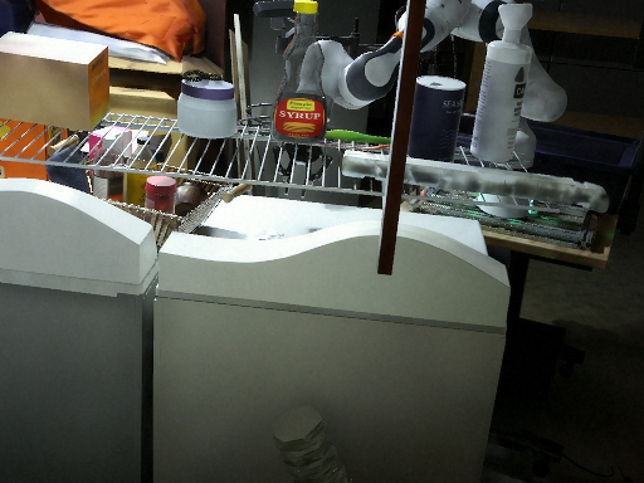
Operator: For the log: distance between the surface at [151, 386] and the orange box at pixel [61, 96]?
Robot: Approximately 0.68 m
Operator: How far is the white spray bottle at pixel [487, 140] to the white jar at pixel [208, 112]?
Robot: Approximately 0.49 m
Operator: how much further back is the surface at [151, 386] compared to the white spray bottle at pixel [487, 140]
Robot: Approximately 0.32 m
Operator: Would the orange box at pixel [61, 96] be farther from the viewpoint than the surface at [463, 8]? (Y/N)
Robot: N
